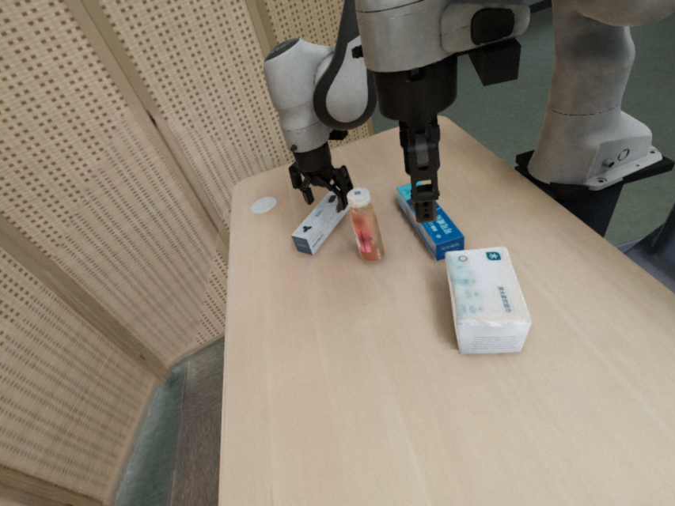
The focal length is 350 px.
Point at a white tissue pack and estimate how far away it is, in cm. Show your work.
Position in the image: (496, 287)
Edge pixels: (482, 248), (497, 353)
Size in the image = sqrt((497 - 482)**2 + (353 - 248)**2) = 106 px
Physical size ~ 16.0 cm
Depth = focal length * physical size / size in the image = 350 * 16.0 / 106 = 52.8 cm
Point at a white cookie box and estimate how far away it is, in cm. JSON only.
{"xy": [330, 206], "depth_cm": 80.8}
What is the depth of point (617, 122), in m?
0.631
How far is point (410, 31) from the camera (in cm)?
27.3
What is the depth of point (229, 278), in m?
0.800
